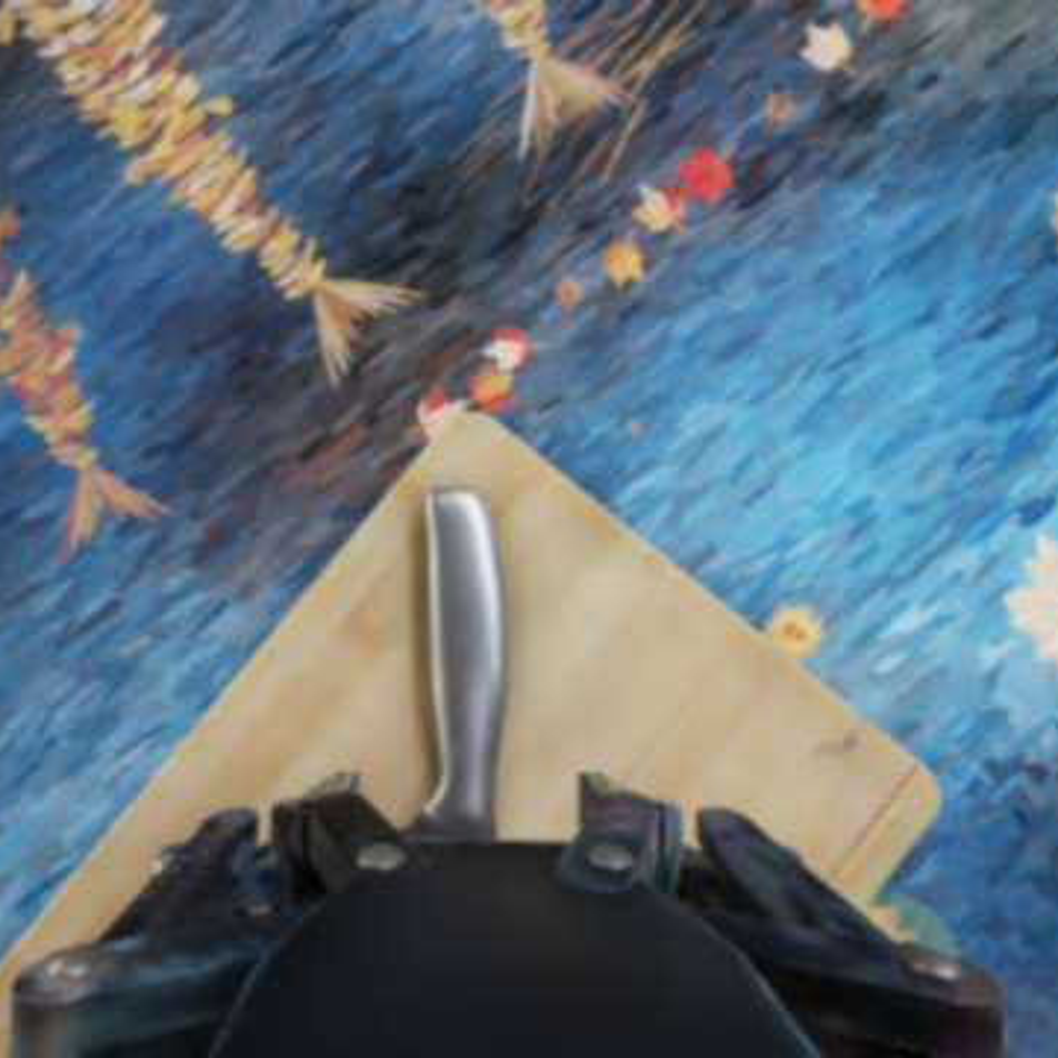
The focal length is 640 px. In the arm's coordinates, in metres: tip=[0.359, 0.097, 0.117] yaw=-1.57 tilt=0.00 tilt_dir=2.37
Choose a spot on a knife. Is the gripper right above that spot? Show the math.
Knife: pixel (471, 603)
Spot straight below the gripper: (463, 756)
Offset right in the picture ≈ 0.003 m
Offset up in the picture ≈ 0.053 m
Picture right, in the arm's axes = (cos(yaw), sin(yaw)) = (cos(-1.57), sin(-1.57)) = (0.001, -1.000)
Picture up, in the arm's axes = (-sin(yaw), cos(yaw)) = (1.000, 0.001)
Move = offset right × picture right + offset up × picture up = 0.003 × (0.001, -1.000) + 0.053 × (1.000, 0.001) = (0.053, -0.003) m
Target = tip + move = (0.359, 0.097) + (0.053, -0.003) = (0.412, 0.094) m
Distance to move = √(0.053² + (-0.003)²) = 0.053 m
Lined up (within 0.02 m)? 0.053 ≥ 0.02, so no
